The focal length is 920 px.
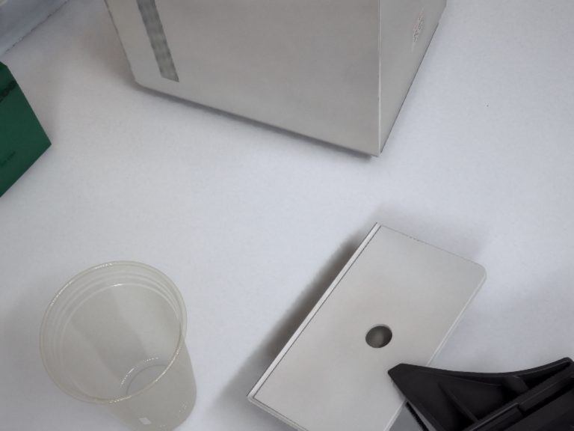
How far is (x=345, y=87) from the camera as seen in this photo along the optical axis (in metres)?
0.713

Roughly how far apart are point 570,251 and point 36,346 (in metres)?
0.436

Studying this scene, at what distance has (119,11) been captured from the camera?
0.748 meters

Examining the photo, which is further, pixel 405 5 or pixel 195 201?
pixel 195 201

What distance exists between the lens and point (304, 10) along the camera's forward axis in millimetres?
653

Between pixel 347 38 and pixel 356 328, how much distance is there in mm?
208

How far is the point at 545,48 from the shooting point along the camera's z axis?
84.0cm

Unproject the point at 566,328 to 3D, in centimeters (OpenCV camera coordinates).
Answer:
(21.5, 8.7, 71.1)

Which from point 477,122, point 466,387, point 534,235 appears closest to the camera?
point 466,387

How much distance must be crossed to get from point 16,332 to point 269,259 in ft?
0.703

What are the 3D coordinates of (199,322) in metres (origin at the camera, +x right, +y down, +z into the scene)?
(-0.070, 0.085, 0.739)

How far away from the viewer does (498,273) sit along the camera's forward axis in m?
0.738

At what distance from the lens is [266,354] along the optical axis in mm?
722

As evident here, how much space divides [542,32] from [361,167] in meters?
0.220

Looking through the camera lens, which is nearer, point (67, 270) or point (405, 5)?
point (405, 5)

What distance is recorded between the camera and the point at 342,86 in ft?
2.342

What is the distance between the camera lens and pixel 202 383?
71.4 cm
